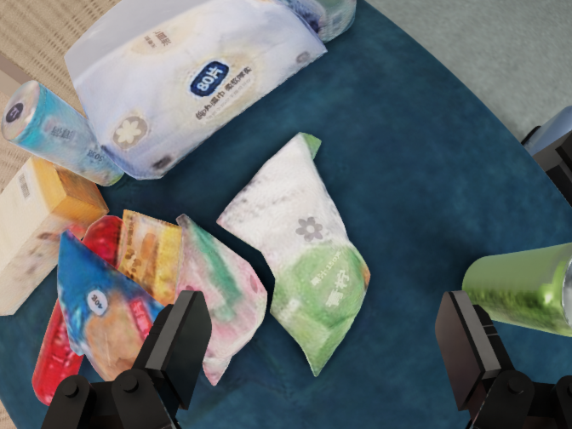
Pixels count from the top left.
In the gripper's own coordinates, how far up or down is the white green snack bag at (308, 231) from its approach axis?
The gripper should go 4 centimetres down.
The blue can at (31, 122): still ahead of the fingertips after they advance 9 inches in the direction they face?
no
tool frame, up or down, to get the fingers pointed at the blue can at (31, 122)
Move up.
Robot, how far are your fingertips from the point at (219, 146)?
Estimated at 24 centimetres.
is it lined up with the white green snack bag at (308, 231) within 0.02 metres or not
no
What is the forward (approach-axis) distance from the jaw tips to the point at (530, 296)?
3 centimetres forward.
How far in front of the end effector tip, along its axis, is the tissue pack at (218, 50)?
It's 19 centimetres.
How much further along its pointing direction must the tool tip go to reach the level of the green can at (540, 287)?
Roughly 3 centimetres ahead of the tips.
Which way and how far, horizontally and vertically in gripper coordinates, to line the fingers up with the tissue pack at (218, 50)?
Go 9 centimetres left and 9 centimetres up.
